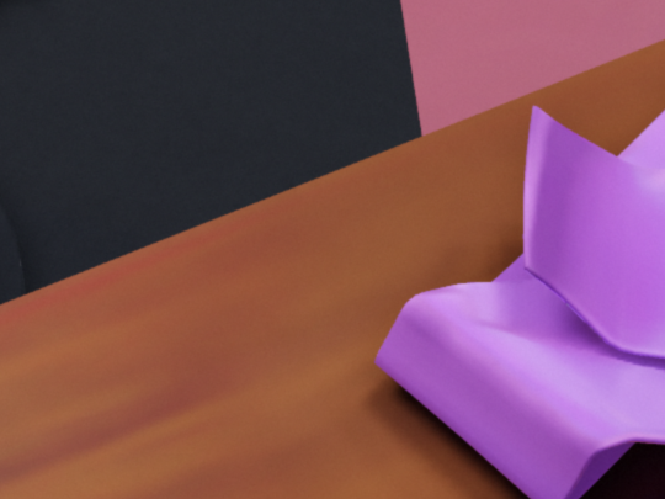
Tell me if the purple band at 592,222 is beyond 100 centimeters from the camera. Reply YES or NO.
NO
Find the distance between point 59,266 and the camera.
about 112.0 centimeters
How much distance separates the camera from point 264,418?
about 60.9 centimeters
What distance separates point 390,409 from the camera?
about 60.9 centimeters
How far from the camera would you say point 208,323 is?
about 62.7 centimeters
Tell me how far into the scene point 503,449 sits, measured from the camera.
about 58.1 centimeters
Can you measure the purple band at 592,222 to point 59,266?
about 53.2 centimeters
